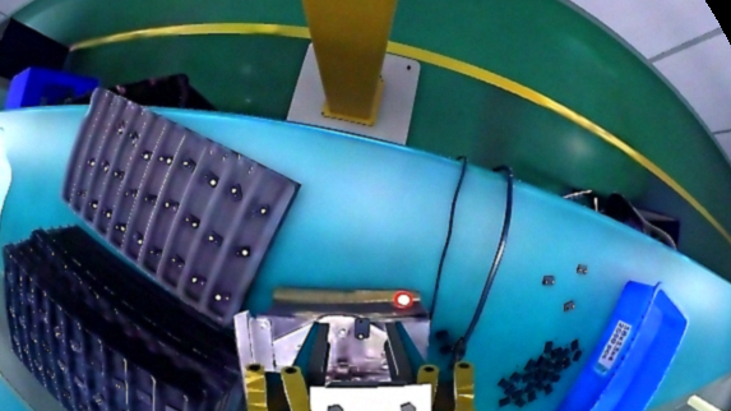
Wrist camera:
- Which way must you shift to be aligned with the slotted component tray seen at <225, 272>: left or right?
- Left
- Which way is the stacked tray seen at <120, 278> from the gripper, left or right?
- Left
- Tell me whether the hand should shift up or down, as the wrist camera sees it, to point at the blue parts bin seen at <632, 332>.
- Down
- how far to strafe and how far to raise or lower to aim at point <300, 189>
- 60 mm to the left / 113 mm up
- What is the lateral distance, with direction, from the gripper tips to the blue parts bin seen at <632, 332>?
- 417 mm to the right
